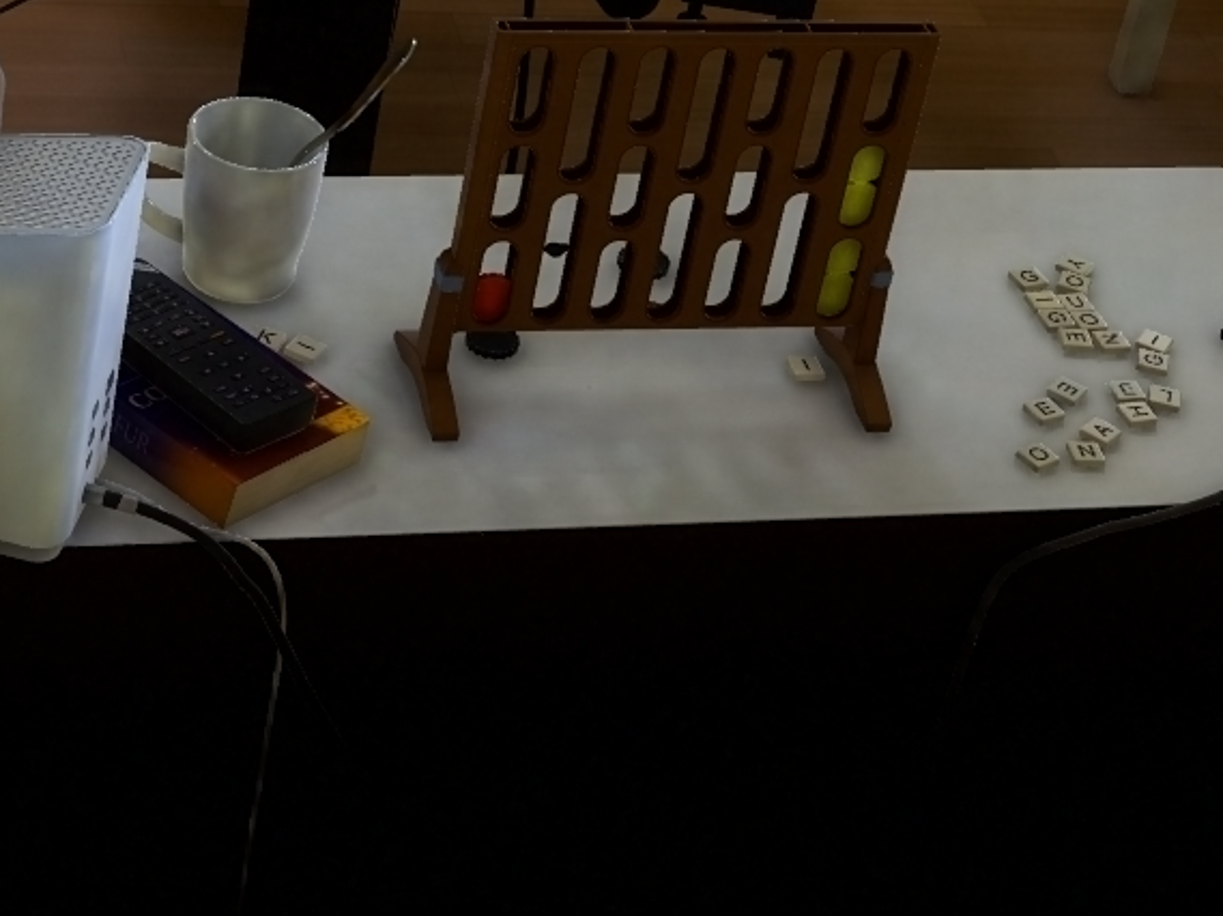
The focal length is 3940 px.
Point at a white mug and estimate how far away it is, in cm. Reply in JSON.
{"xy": [235, 248], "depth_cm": 228.7}
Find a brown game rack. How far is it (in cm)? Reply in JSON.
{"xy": [643, 233], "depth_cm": 223.0}
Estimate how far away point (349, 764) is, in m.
2.190
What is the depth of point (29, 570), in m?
2.110
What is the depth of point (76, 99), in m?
3.653
